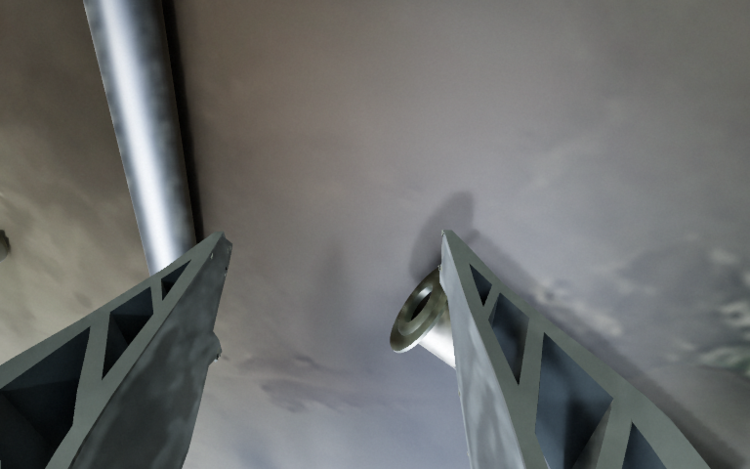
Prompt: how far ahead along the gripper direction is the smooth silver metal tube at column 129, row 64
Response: About 3.4 inches.

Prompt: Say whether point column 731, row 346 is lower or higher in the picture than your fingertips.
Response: Lower.

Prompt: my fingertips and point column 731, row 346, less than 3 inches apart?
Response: No.

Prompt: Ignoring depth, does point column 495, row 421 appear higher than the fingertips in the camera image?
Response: No.

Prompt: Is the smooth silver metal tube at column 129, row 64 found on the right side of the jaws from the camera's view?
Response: No.

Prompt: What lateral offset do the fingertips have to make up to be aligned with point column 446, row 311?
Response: Right by 1.2 inches.

